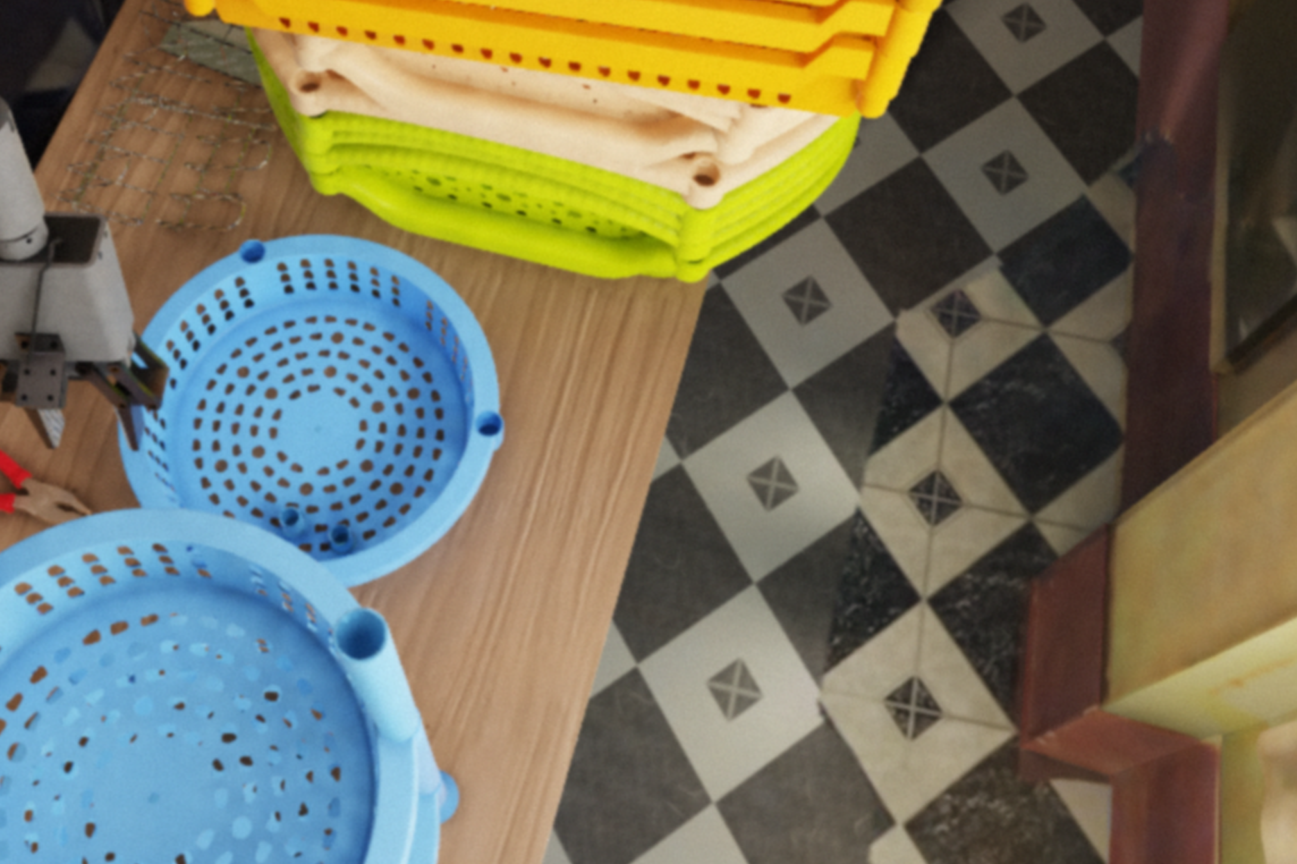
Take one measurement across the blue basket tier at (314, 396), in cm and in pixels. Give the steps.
True size ≈ 29.3 cm
Endpoints: (144, 329), (488, 465)
Size in the image = √((488 − 144)² + (465 − 329)²) = 370 px
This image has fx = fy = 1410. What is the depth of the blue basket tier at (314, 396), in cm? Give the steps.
Distance from the camera = focal length × true size ÷ size in the image = 1410 × 29.3 ÷ 370 = 111.7 cm
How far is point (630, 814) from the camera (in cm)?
170.4
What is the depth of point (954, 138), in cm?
210.6
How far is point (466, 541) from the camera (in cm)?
110.5
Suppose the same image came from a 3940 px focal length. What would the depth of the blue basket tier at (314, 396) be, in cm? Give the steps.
Distance from the camera = focal length × true size ÷ size in the image = 3940 × 29.3 ÷ 370 = 312.0 cm
